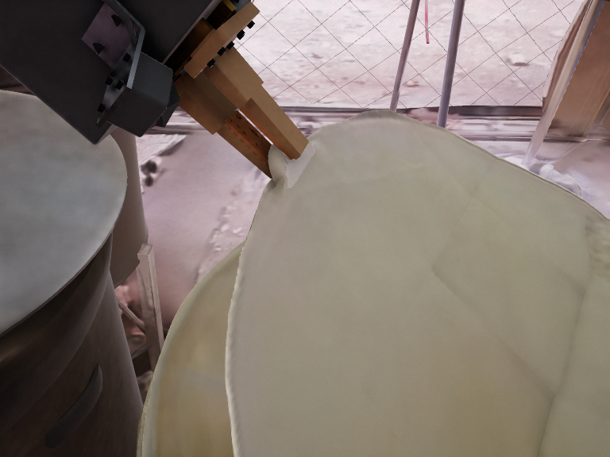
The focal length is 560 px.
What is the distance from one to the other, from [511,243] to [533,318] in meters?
0.057

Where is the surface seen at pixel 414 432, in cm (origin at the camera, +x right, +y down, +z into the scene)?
(4.8, 8.9, 24.5)

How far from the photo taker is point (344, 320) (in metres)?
0.253

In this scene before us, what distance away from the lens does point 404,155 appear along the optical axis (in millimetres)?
361

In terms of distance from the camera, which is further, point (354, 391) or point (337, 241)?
point (337, 241)

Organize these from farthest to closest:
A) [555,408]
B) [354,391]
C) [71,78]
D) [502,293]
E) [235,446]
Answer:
[502,293] → [555,408] → [71,78] → [354,391] → [235,446]

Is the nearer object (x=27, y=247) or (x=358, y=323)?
(x=358, y=323)

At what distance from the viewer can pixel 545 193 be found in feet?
1.430

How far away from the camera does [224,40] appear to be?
229 millimetres

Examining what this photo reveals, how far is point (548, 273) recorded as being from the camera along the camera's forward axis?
14.61 inches

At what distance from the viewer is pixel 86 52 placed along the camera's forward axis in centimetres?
24.9

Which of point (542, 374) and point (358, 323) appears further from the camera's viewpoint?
point (542, 374)

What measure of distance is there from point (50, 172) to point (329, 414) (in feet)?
1.034

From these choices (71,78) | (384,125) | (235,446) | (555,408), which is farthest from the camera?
(384,125)

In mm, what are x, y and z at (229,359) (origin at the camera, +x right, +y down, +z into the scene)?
(-29, 50, 215)

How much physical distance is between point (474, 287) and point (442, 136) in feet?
0.426

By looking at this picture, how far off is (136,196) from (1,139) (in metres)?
0.508

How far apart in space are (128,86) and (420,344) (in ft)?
0.578

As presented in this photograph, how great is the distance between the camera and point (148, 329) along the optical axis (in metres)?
1.154

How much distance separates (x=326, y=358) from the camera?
23.6 cm

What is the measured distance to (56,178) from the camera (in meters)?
0.427

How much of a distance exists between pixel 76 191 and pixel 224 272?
0.139 m

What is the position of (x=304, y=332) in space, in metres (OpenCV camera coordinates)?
(0.000, 0.044, 0.236)
